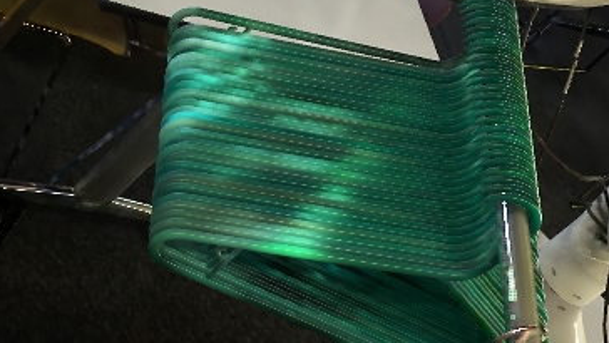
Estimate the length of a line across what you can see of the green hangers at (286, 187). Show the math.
Real size ≈ 30.6 cm
Edges: (152, 196), (535, 171)
Size in pixels = √((535 - 152)² + (196 - 171)²) = 384 px
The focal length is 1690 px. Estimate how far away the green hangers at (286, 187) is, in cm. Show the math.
Depth = focal length × real size / size in pixels = 1690 × 30.6 / 384 = 134.7 cm
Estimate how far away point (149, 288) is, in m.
3.338
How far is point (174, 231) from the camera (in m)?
1.321
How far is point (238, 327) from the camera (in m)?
3.436
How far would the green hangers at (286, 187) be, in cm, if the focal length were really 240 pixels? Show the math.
Depth = focal length × real size / size in pixels = 240 × 30.6 / 384 = 19.1 cm
